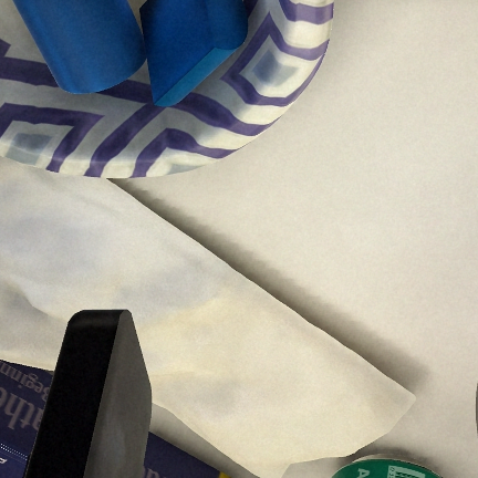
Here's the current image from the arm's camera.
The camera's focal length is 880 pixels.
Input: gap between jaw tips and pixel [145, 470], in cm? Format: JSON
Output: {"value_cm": 34.1}
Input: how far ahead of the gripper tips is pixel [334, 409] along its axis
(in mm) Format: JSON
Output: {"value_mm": 140}
